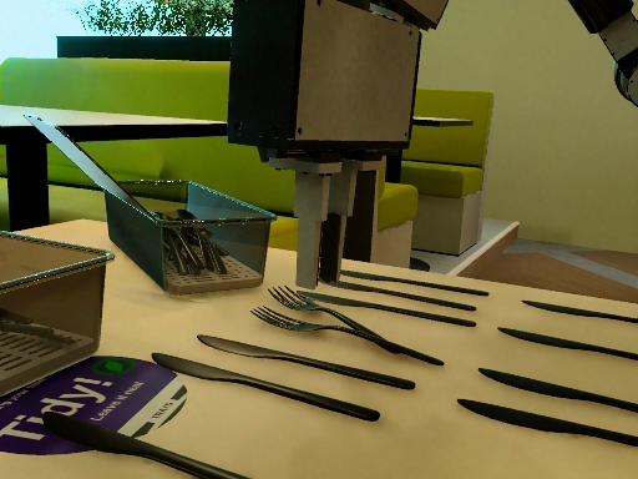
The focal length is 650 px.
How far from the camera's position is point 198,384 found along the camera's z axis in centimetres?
38.7

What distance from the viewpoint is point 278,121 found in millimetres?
347

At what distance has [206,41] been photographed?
6.965 ft

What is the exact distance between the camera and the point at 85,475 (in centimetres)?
29.0

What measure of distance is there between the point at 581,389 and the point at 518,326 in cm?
11.8

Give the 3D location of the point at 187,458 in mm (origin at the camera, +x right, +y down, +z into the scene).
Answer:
(-61, 102, 302)

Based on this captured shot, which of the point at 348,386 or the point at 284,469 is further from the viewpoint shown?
the point at 348,386

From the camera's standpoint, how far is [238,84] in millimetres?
358

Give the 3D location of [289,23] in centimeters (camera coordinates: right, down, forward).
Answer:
(-1.5, -11.2, 33.6)

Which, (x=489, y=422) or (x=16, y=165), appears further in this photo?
(x=16, y=165)

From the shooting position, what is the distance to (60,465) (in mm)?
297

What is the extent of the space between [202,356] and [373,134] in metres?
0.18

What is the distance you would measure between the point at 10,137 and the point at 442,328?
694 millimetres

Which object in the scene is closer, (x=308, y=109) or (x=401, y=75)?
(x=308, y=109)

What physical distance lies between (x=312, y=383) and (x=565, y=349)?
200mm

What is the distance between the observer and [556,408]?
0.38 meters

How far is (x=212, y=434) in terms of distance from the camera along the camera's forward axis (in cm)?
33.1
